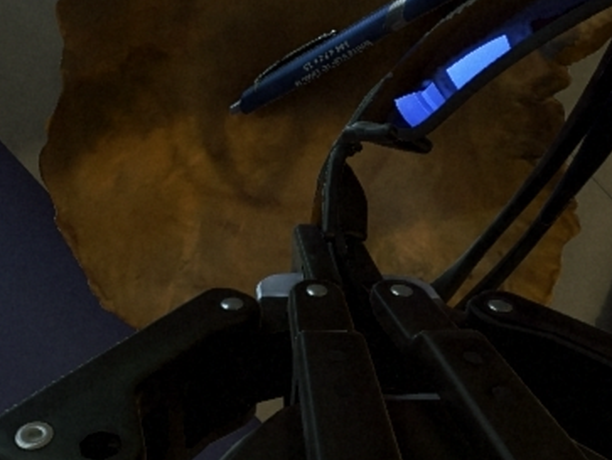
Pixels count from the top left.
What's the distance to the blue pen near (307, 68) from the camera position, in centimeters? 26.1cm.
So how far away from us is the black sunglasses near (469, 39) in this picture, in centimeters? 13.6cm.
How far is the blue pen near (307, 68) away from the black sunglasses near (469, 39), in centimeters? 13.3cm.
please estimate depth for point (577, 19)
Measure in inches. 4.9in.
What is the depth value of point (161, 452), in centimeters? 10.5cm.
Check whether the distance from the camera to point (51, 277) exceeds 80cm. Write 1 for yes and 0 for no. 0
